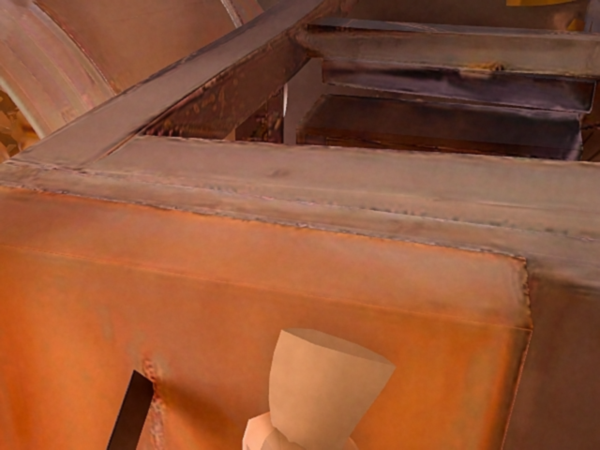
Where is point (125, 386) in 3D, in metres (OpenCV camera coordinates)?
(-0.037, 0.034, 0.133)

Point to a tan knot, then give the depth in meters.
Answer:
(330,396), 0.105 meters

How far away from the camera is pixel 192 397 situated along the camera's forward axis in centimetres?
12.9

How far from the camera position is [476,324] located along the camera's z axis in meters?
0.10

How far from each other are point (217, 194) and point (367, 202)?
3.8cm

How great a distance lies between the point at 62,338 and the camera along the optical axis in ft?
0.43

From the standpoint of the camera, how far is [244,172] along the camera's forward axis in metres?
0.18

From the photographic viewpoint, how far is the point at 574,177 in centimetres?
16.4

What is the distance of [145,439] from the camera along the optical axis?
0.456 feet

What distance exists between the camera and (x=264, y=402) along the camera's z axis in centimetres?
12.5

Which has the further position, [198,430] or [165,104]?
[165,104]

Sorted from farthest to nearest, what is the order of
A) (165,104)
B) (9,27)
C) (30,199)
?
(9,27) > (165,104) > (30,199)

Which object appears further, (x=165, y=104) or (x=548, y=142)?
(x=548, y=142)

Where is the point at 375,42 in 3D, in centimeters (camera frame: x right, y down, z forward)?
(4.6, -11.0, 38.5)

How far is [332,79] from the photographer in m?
0.38

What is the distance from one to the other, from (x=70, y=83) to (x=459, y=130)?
199 mm

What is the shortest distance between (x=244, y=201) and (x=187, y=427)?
0.05 m

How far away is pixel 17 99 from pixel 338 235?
0.613ft
